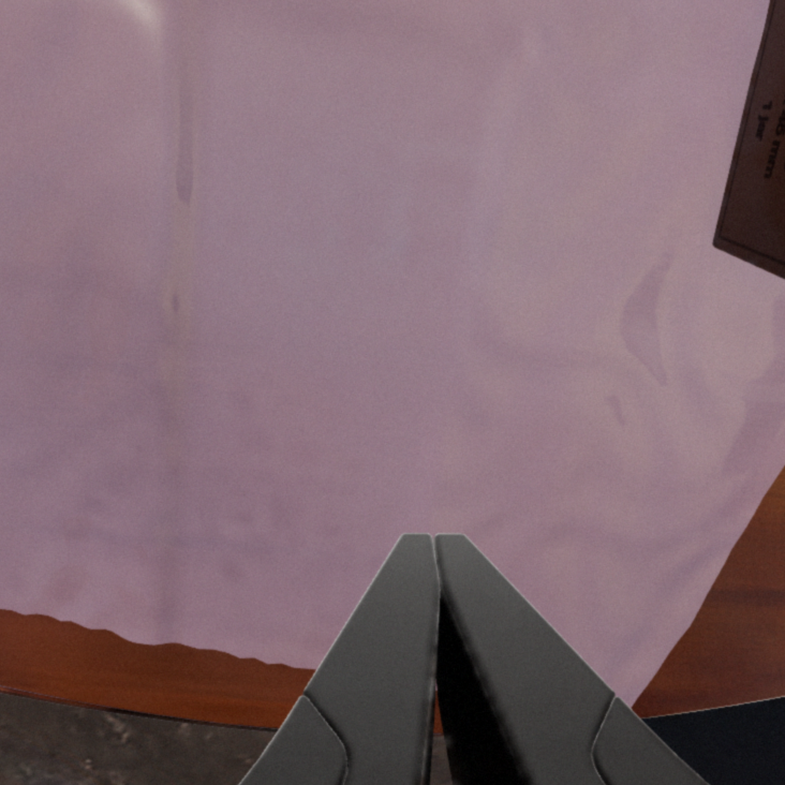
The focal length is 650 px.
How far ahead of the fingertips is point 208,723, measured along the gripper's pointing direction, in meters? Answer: 0.053
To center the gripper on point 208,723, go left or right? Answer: left
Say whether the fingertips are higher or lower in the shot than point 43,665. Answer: higher
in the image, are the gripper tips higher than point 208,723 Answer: yes
